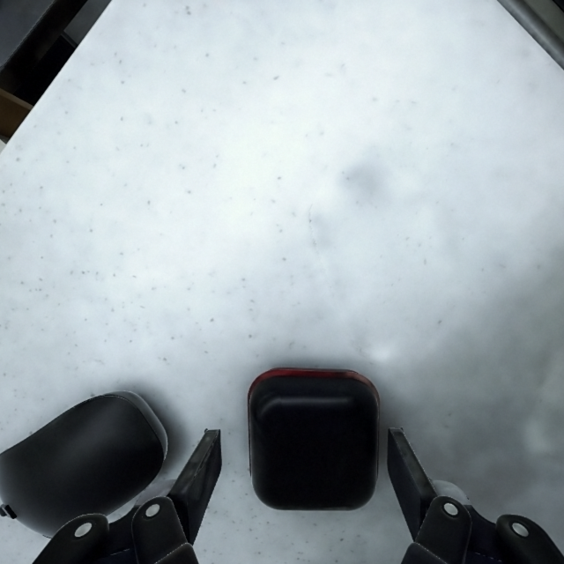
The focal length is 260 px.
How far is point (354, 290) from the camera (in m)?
0.153
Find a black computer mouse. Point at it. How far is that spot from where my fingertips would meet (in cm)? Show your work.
Where the fingertips would meet: pixel (305, 430), depth: about 14.6 cm
Black computer mouse: pixel (85, 456), depth: about 13.5 cm
Ahead = object depth - fingertip depth = 13.5 - 14.6 = -1.1 cm
Right of the fingertips: about -11.2 cm
Down from the fingertips: about 0.7 cm
Total distance = sqrt(ahead^2 + right^2 + down^2) = sqrt((-1.1)^2 + (-11.2)^2 + 0.7^2) = 11.3 cm
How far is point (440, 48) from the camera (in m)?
0.139
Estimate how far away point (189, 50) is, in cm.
14.1
